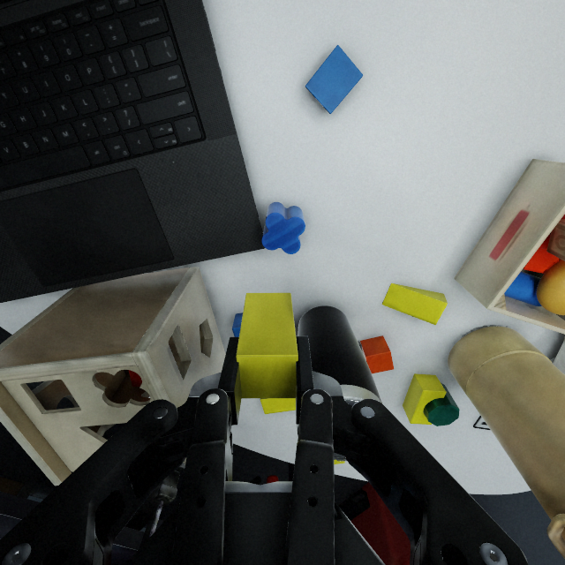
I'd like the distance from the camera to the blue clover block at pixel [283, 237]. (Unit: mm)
Depth: 275mm.
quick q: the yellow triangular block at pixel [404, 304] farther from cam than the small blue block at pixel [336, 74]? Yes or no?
yes
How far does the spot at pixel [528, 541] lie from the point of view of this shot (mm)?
It's about 1226mm away.
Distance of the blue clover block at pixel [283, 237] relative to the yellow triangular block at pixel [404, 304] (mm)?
About 166mm apart.
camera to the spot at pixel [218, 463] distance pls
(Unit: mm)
The spot at pixel [218, 463] sits about 92mm away.
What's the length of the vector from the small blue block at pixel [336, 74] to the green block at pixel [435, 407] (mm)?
Just about 374mm.
